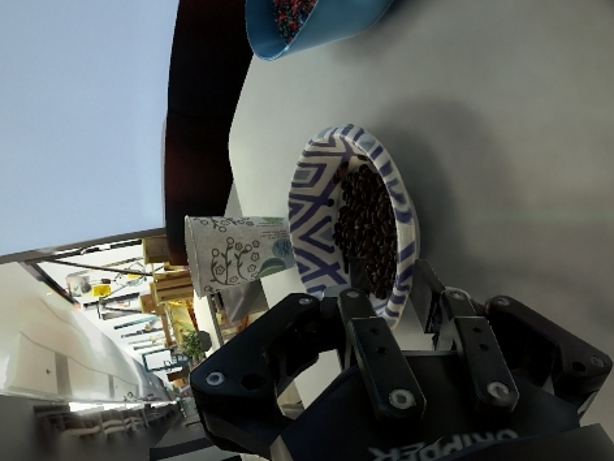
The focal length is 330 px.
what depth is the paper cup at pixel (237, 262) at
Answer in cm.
roughly 31 cm

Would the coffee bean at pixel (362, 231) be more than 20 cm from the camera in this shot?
yes

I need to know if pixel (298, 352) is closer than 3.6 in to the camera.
no

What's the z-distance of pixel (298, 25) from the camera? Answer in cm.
roughly 22 cm

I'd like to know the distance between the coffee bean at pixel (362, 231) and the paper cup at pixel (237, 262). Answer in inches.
roughly 5 in

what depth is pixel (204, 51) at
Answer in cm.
roughly 90 cm

